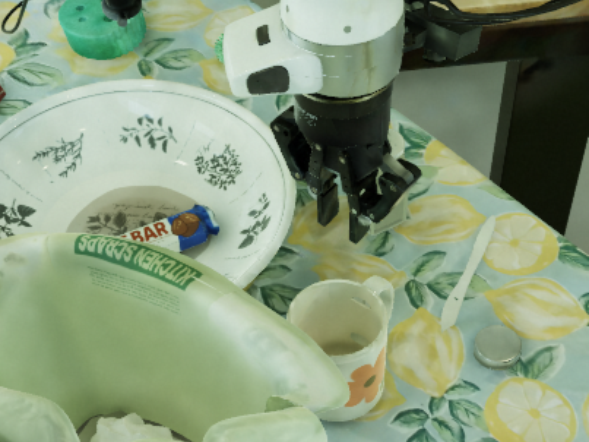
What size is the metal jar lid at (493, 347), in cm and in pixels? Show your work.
True span ≈ 4.1 cm
Opposite edges: (473, 347), (521, 347)
Span in pixels = 521 - 473 = 48 px
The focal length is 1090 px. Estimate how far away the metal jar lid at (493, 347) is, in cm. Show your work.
Depth = focal length × true span / span in pixels = 1090 × 4.1 / 48 = 93.1 cm
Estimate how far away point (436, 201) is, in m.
1.089
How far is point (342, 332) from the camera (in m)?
0.972
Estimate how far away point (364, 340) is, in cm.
96.2
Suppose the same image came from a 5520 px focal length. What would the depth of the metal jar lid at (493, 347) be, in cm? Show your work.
Depth = focal length × true span / span in pixels = 5520 × 4.1 / 48 = 471.5 cm
